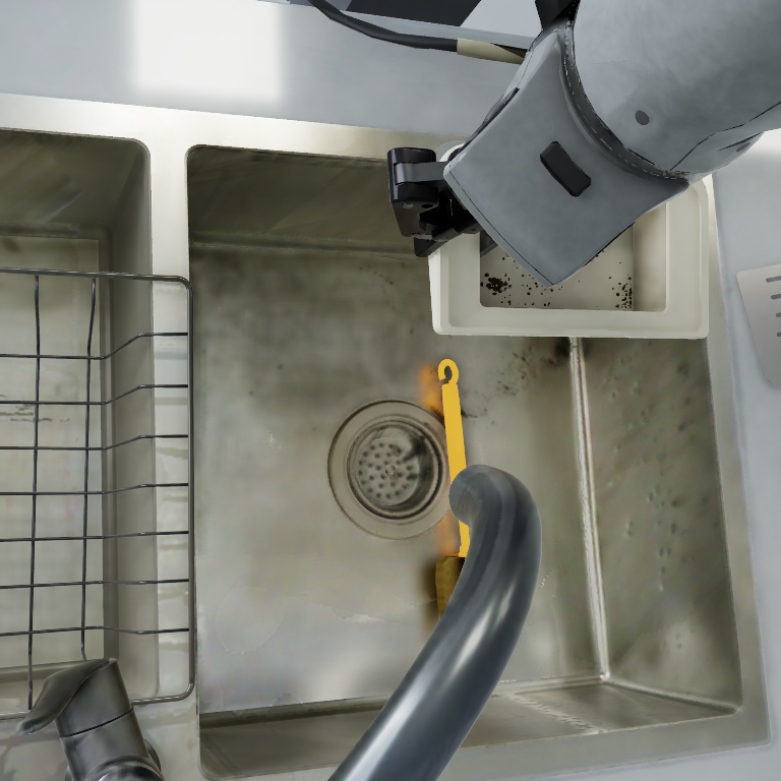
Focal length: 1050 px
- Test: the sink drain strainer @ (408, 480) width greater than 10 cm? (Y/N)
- N
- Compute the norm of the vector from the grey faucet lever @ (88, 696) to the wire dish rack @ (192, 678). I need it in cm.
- 9.1 cm
